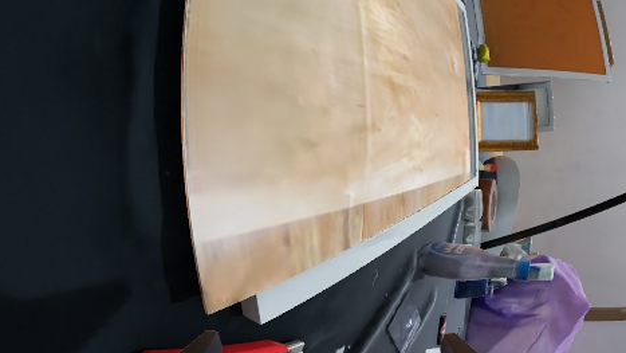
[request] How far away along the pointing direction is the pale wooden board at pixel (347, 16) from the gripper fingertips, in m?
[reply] Roughly 0.195 m
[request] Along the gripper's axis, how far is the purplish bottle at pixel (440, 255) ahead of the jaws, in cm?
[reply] Roughly 28.0 cm
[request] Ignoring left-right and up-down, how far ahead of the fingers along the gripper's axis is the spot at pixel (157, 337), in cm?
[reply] Roughly 2.6 cm
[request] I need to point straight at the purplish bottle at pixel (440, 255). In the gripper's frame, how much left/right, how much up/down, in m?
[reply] 0.147 m right, then 0.146 m down
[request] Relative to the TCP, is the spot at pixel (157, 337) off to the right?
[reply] No
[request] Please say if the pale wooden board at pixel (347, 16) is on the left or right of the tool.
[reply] Right
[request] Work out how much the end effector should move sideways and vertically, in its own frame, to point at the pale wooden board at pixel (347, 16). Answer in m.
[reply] 0.011 m right, then 0.147 m up
